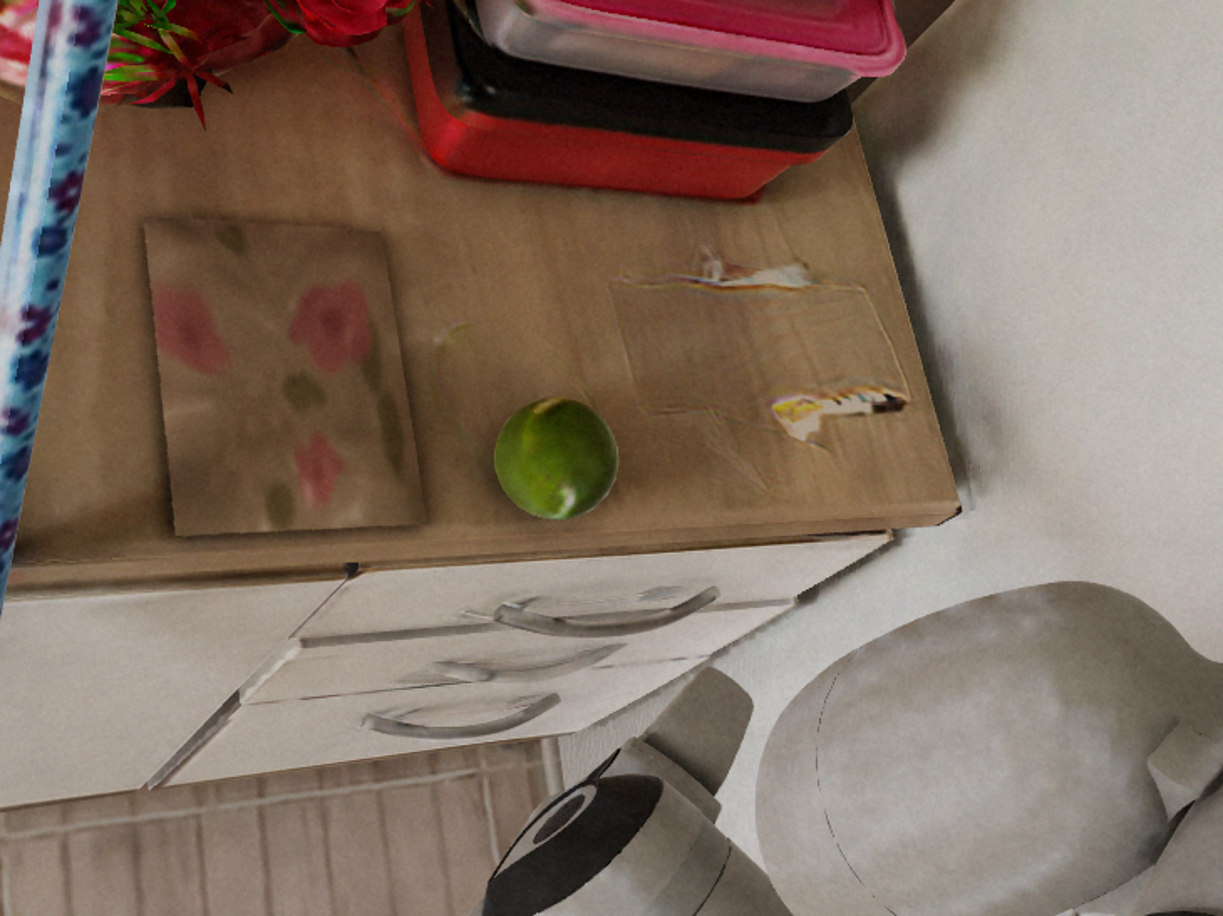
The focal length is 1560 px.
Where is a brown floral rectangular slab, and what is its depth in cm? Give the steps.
Position in the image: (238, 310)
Opposite edges: (161, 383), (401, 359)
Size in the image = sqrt((401 - 161)**2 + (383 - 359)**2) = 241 px
Actual size ~ 12.9 cm
Distance from the camera = focal length * actual size / size in the image = 1560 * 12.9 / 241 = 83.5 cm
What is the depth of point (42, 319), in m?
0.628
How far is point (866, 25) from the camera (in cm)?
98.5
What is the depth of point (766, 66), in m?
0.955
